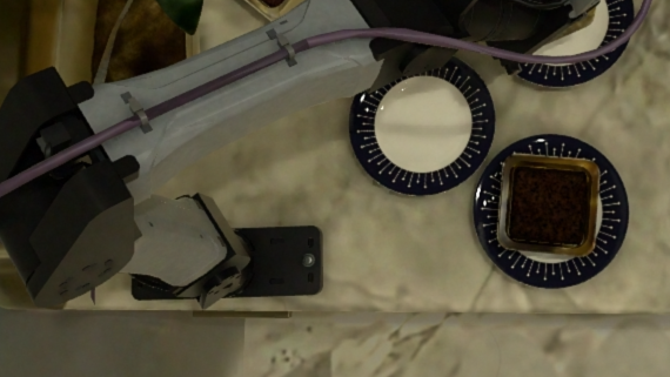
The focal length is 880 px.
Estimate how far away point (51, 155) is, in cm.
47.8
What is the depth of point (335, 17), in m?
0.56
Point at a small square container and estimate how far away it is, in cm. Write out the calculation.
Position in the image: (544, 209)
Edge pixels: (499, 200), (596, 209)
Size in the image = sqrt((596 - 499)^2 + (209 - 200)^2) = 97 px
Real size ≈ 9.1 cm
Distance = focal length * real size / size in the image = 880 * 9.1 / 97 = 82.6 cm
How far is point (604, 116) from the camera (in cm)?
89.0
